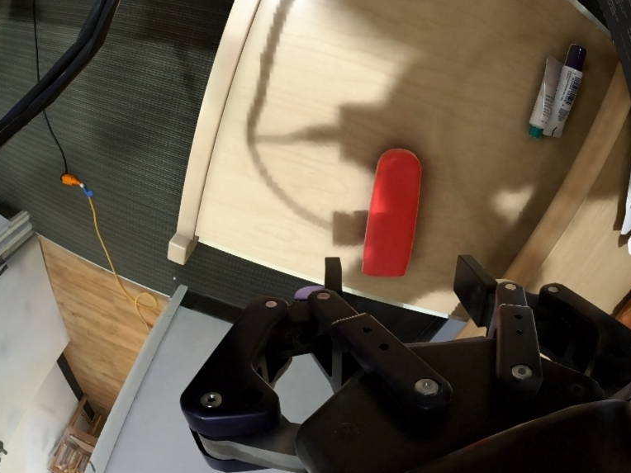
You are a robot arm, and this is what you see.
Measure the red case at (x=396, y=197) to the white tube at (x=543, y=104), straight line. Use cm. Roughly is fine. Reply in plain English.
roughly 14 centimetres
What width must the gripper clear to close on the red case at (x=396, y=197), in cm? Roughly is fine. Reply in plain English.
It measures about 4 centimetres.
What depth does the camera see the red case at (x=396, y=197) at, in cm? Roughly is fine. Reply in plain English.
The red case at (x=396, y=197) sits about 25 centimetres away.
